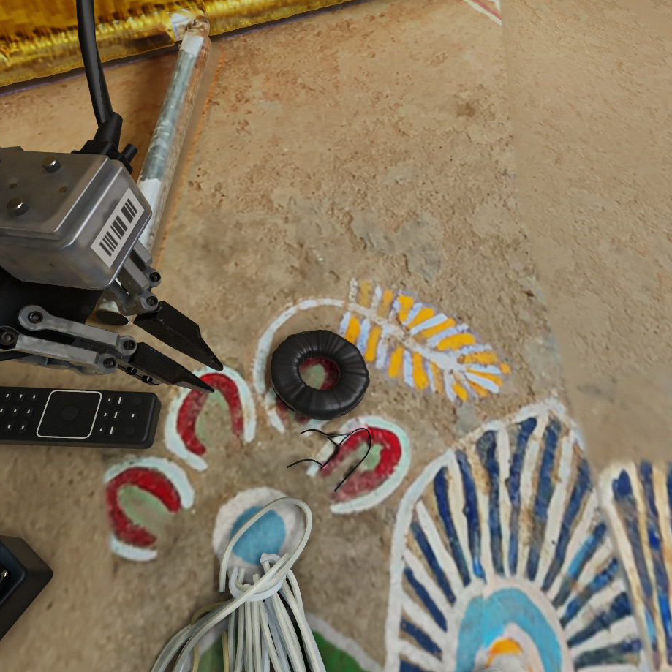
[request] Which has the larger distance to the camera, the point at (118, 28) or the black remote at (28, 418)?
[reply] the point at (118, 28)
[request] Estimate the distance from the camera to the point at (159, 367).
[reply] approximately 237mm
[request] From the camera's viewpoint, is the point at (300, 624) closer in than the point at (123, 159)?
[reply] no
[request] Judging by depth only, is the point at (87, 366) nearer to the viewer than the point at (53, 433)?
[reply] yes
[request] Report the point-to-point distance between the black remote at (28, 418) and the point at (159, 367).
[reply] approximately 185mm
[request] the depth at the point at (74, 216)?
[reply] approximately 141mm
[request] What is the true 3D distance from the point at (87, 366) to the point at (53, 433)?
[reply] approximately 176mm
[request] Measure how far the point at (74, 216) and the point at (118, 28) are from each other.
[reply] approximately 581mm
